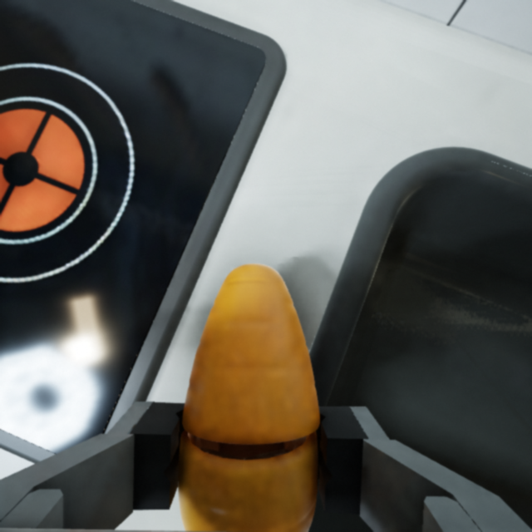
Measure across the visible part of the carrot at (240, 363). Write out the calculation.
Physical size ≈ 3.1 cm
Opposite edges: (191, 372), (309, 352)
Apparent size = √((309 - 191)² + (372 - 352)²) = 120 px
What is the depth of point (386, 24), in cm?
12.5
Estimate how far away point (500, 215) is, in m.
0.131
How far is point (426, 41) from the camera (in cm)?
12.5
